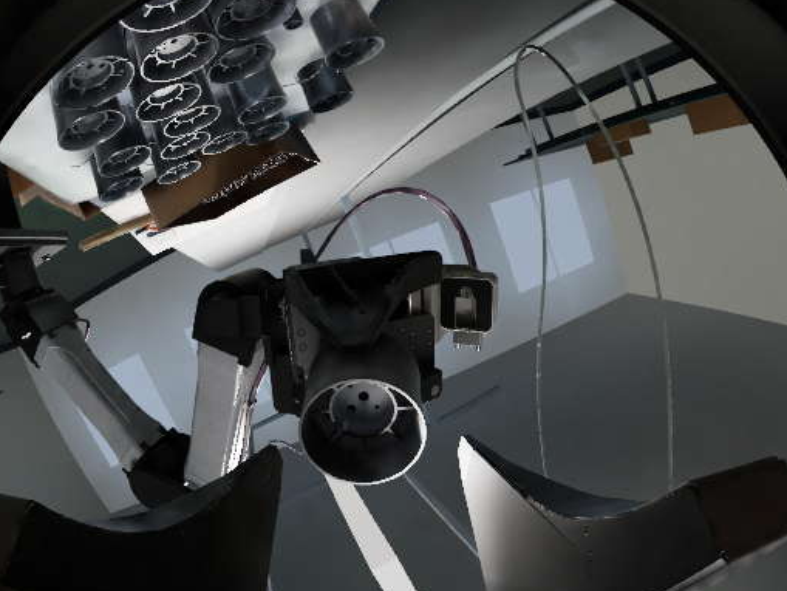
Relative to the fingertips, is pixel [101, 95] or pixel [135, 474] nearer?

Pixel [101, 95]

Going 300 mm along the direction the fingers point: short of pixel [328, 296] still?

No

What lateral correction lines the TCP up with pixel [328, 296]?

Left 21 mm

